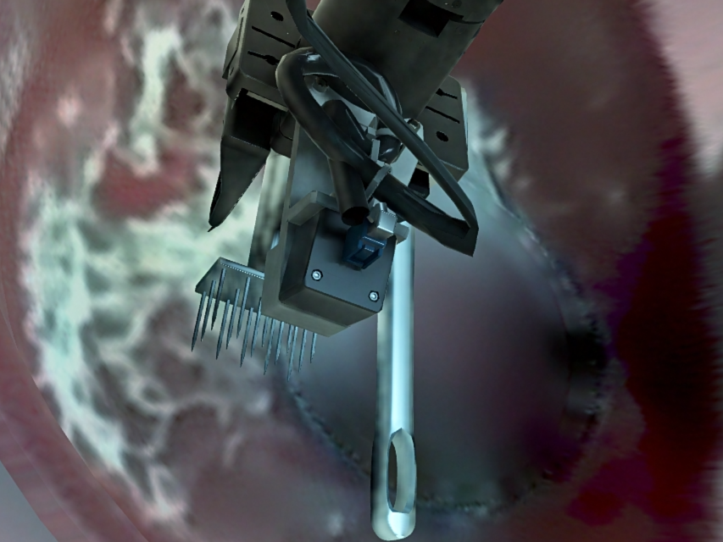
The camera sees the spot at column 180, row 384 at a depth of 42.5 centimeters.
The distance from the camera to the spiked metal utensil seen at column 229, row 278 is 43.0 centimeters.
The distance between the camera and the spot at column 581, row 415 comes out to 51.8 centimeters.
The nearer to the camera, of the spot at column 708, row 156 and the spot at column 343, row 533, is the spot at column 343, row 533.
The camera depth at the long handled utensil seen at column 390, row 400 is 45.0 centimeters.
